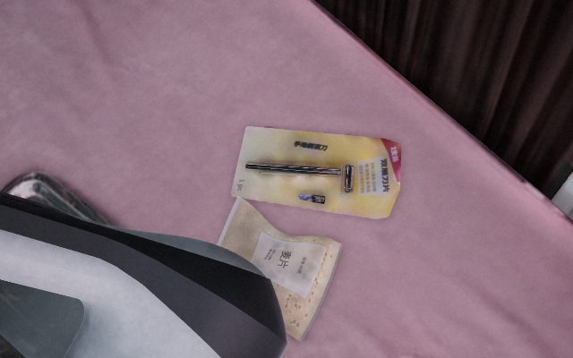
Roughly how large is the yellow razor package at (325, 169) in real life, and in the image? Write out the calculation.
Real span ≈ 19.0 cm
Edge pixels: (239, 156), (400, 182)
Span in pixels = sqrt((400 - 239)^2 + (182 - 156)^2) = 163 px
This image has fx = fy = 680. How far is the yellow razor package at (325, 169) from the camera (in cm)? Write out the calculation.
Distance = focal length * real span / span in pixels = 680 * 19.0 / 163 = 79.3 cm
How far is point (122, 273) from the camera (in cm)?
30.8
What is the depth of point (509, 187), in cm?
76.4
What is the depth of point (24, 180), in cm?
79.2
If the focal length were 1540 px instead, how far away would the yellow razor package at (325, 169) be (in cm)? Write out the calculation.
Distance = focal length * real span / span in pixels = 1540 * 19.0 / 163 = 179.5 cm
